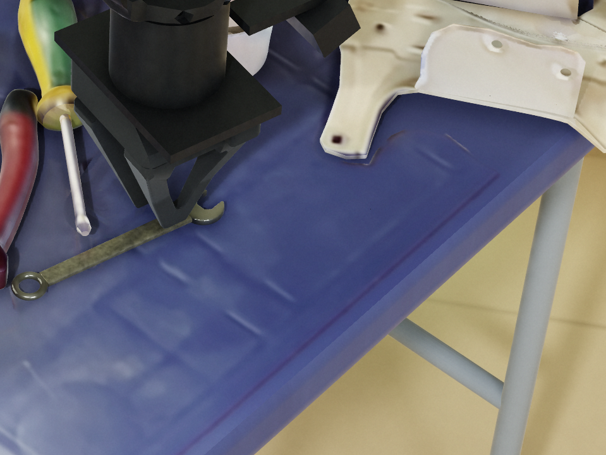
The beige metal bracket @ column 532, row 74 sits 1.44 metres from the camera.
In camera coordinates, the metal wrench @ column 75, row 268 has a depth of 1.37 metres.
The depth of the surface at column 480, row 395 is 1.93 metres.
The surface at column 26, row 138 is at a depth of 1.41 metres.
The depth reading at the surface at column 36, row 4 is 1.47 metres.
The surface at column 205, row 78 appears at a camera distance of 1.30 metres.
